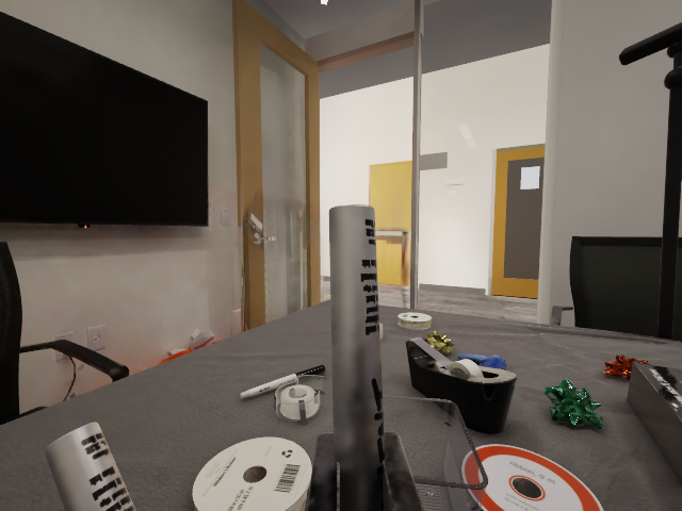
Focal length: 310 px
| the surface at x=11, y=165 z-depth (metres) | 1.1 |
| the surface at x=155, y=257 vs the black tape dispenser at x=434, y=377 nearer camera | black tape dispenser at x=434, y=377 |
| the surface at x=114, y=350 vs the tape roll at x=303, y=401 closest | tape roll at x=303, y=401 |
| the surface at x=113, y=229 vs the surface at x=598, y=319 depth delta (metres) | 0.3 |
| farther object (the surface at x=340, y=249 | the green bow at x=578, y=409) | green bow at x=578, y=409 |
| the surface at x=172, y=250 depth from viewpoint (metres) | 1.8 |
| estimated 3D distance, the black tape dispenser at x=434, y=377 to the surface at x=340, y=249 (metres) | 0.4 |
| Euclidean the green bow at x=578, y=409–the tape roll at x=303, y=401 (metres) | 0.3 |
